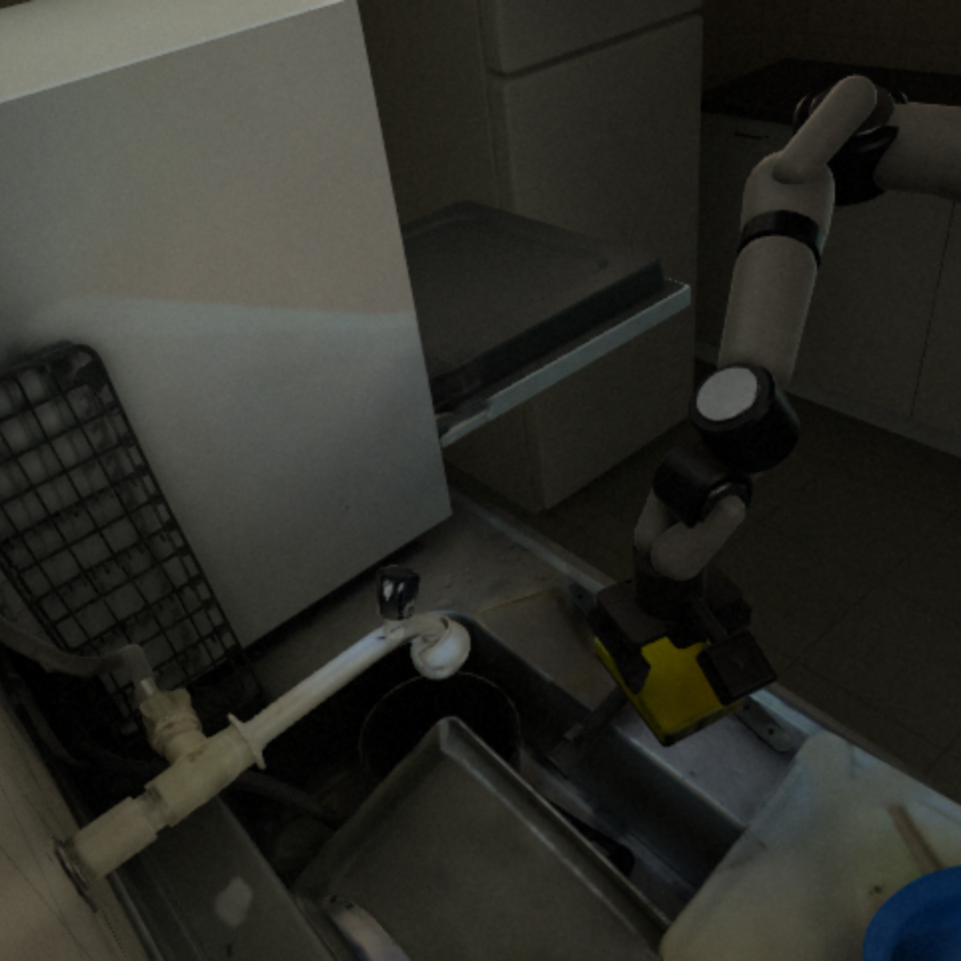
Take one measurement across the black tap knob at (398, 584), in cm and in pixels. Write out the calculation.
Physical span ≈ 3.7 cm
Endpoints: (398, 564), (398, 620)
Apparent span = 620 - 564 = 56 px
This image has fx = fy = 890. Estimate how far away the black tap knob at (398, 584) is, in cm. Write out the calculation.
Distance = focal length · physical span / apparent span = 890 · 3.7 / 56 = 58.8 cm
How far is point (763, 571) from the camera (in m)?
2.298
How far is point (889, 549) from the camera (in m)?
2.305
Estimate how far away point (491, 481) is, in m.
2.676
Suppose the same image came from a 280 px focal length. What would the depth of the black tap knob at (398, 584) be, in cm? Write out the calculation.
Distance = focal length · physical span / apparent span = 280 · 3.7 / 56 = 18.5 cm
